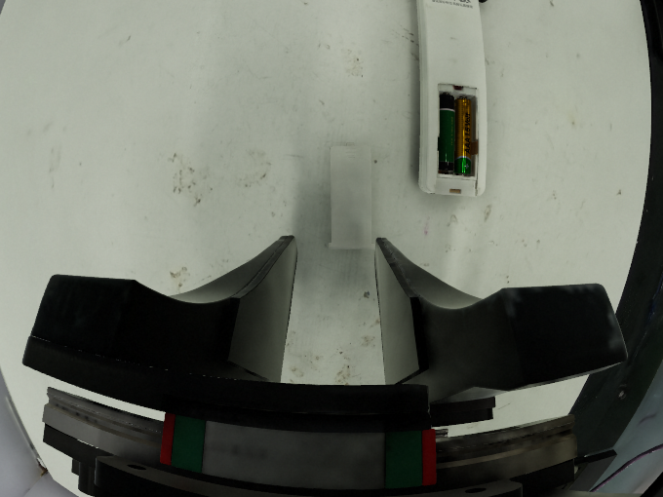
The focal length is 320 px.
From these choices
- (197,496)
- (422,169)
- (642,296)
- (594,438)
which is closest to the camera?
(197,496)

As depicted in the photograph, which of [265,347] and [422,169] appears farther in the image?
[422,169]

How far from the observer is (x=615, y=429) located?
8.59 inches

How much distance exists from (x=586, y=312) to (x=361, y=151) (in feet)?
0.520

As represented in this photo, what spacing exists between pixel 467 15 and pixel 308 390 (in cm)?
19.9

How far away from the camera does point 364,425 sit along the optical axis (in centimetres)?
2.9

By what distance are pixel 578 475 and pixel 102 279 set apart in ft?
1.487

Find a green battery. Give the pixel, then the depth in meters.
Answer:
(443, 141), 0.157 meters

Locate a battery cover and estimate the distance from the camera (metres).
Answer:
[358, 223], 0.186 metres

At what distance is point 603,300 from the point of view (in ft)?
0.110

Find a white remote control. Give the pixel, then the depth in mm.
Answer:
[461, 78], 145 mm

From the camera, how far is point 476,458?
0.099ft

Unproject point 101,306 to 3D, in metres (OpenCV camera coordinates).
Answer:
(-0.032, 0.008, 0.036)

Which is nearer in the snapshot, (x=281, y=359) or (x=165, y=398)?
(x=165, y=398)

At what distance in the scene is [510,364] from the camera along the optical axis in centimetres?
3.3

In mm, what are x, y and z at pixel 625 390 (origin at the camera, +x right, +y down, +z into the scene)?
(309, 151, 207)

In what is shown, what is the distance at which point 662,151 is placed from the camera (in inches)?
6.20

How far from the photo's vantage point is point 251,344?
8.5cm

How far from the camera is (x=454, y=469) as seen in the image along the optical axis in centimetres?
2.9
